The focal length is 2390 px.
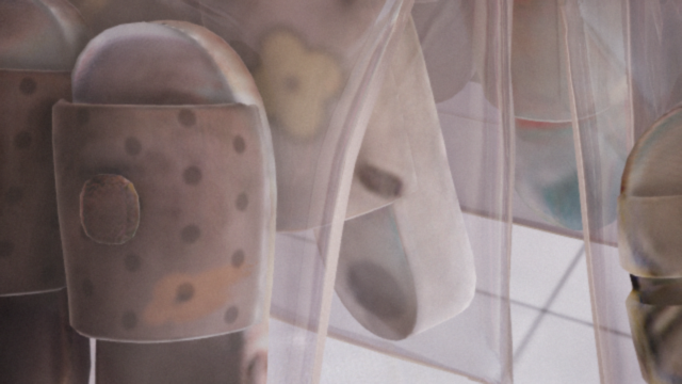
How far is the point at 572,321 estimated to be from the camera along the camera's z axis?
62.36 inches

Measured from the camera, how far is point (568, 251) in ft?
5.391

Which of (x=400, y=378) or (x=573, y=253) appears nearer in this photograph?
(x=400, y=378)

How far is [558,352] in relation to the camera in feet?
5.116

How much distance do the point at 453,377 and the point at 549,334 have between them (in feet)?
0.254

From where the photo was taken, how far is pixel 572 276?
162.1cm

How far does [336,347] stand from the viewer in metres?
1.563

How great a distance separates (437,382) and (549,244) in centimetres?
16.4

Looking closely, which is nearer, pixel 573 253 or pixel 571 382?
pixel 571 382

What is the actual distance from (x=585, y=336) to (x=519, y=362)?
0.052 m

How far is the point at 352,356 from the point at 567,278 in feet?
0.547

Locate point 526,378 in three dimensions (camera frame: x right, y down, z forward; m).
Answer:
(0.120, 0.120, 1.539)

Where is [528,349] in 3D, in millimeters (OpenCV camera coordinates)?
(122, 103, 1562)

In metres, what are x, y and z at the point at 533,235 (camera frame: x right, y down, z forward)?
(0.134, 0.030, 1.657)

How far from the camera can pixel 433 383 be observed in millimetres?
1535

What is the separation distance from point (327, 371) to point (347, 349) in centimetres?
2.6

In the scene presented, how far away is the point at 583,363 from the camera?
1.551 metres

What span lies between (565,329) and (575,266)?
6.7cm

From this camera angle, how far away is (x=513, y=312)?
1592 mm

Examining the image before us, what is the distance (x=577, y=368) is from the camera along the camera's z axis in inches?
60.90
